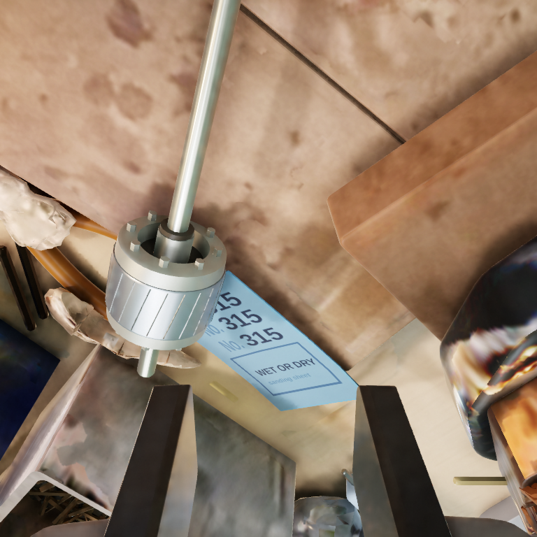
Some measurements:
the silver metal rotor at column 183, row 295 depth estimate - 21 cm
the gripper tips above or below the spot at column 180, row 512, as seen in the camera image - above
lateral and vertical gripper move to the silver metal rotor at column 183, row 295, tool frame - 3 cm to the left / 2 cm down
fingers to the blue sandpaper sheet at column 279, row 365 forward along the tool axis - 16 cm
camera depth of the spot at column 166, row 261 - 20 cm
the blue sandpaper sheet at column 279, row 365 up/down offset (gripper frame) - 9 cm down
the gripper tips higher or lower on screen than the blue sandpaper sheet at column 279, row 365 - lower
